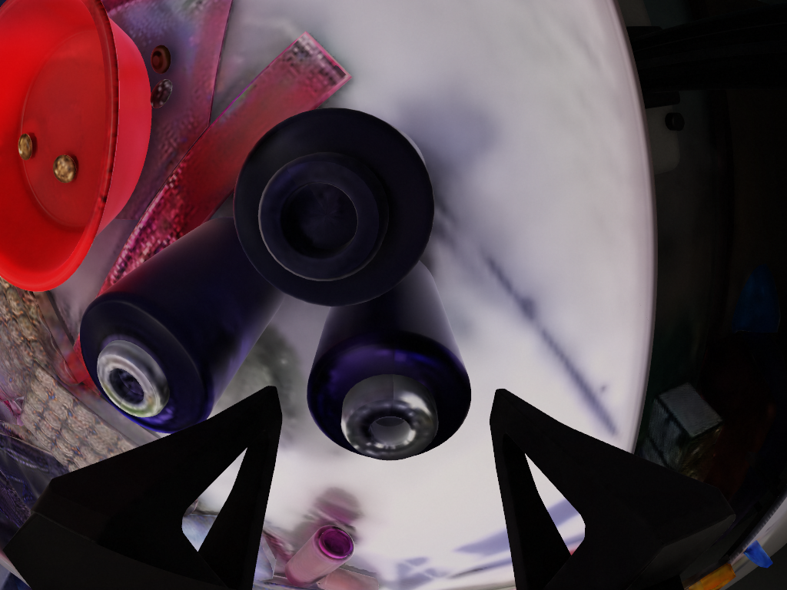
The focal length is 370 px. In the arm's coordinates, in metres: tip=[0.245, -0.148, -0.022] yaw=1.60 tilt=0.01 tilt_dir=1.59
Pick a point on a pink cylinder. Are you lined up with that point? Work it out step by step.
Pink cylinder: at (313, 568)
Going straight down, the gripper lands at: (387, 302)
Offset right in the image ≈ -0.060 m
Offset up in the image ≈ -0.229 m
Image right, in the arm's axes = (cos(yaw), sin(yaw)) = (cos(1.60), sin(1.60)) = (-0.029, 1.000)
Image up, in the arm's axes = (-sin(yaw), cos(yaw)) = (-1.000, -0.029)
Move = offset right * image right + offset up * image up = -0.060 * (-0.029, 1.000) + (-0.229) * (-1.000, -0.029) = (0.231, -0.053) m
Target = tip + move = (0.245, -0.148) + (0.231, -0.053) = (0.476, -0.201) m
Length of the move = sqrt(0.231^2 + (-0.053)^2) = 0.237 m
Lined up (within 0.02 m)? 0.237 >= 0.02, so no
